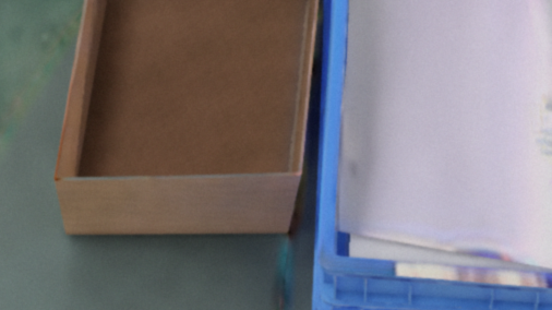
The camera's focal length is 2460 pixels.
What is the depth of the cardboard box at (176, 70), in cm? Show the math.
Physical span ≈ 40.6 cm
Endpoints: (74, 60), (310, 84)
Span in the image = √((310 - 74)² + (84 - 60)²) = 237 px
Depth = focal length × physical span / span in the image = 2460 × 40.6 / 237 = 421.4 cm
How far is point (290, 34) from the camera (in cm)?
432.1
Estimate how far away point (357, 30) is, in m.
3.79
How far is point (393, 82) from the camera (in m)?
3.76
